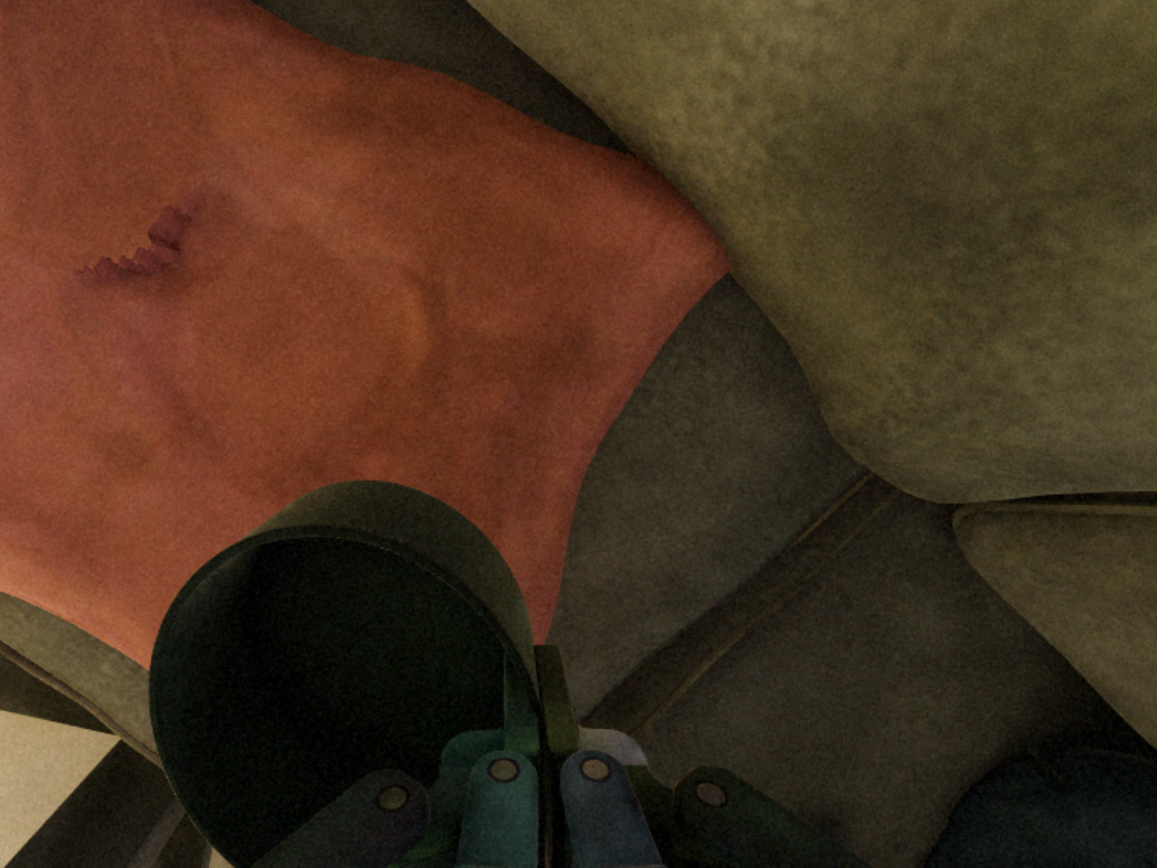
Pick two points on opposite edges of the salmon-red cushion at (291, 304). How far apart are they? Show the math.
Real size ≈ 33.5 cm
Edges: (140, 663), (395, 61)
Size in the image = √((395 - 140)² + (663 - 61)²) = 654 px
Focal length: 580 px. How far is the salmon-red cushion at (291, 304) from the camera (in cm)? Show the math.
Distance from the camera = focal length × real size / size in the image = 580 × 33.5 / 654 = 29.7 cm
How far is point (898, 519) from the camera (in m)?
0.397
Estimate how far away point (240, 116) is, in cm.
28.3
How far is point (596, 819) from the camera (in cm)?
9.2
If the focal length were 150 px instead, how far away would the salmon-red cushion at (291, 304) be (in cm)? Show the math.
Distance from the camera = focal length × real size / size in the image = 150 × 33.5 / 654 = 7.7 cm
